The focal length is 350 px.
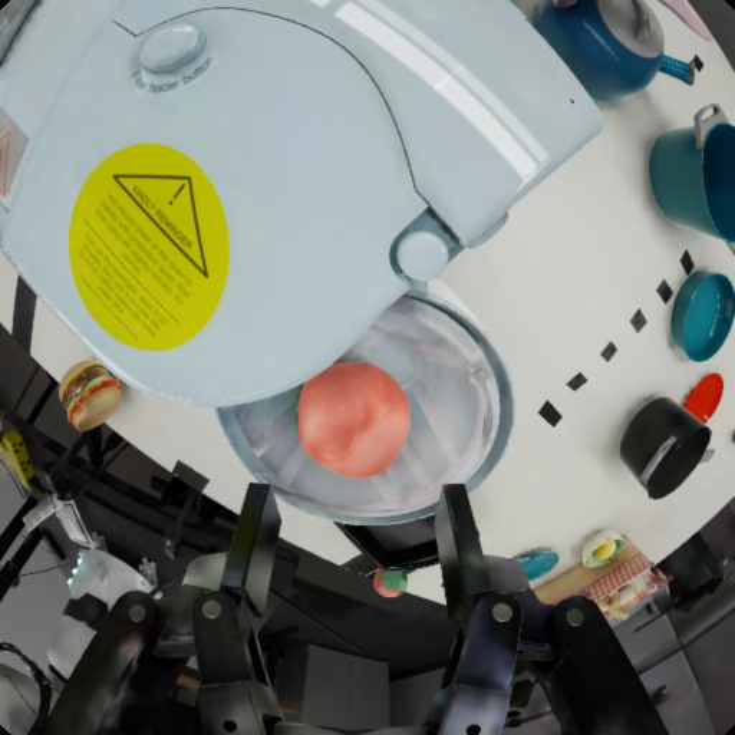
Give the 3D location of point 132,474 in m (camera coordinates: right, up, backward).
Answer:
(-1.211, -0.552, -1.485)

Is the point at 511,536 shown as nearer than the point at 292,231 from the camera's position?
No

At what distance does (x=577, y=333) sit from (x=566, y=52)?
0.268 metres

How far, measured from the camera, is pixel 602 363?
1.081 ft

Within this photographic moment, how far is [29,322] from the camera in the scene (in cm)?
31.1

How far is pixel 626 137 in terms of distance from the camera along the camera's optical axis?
0.221 metres

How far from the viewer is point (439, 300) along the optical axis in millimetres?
107

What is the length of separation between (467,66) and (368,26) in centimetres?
2.7

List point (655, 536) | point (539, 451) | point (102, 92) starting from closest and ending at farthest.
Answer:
1. point (102, 92)
2. point (539, 451)
3. point (655, 536)

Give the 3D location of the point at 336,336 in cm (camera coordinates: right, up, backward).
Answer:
(-0.9, 0.9, -9.8)

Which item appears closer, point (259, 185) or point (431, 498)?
point (259, 185)

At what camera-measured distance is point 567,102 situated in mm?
65

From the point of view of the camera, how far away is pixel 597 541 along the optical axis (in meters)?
0.443

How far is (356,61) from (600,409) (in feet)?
1.394

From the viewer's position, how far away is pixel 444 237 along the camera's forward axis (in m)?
0.089

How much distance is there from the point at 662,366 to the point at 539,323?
204mm

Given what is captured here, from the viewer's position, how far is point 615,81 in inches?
6.57
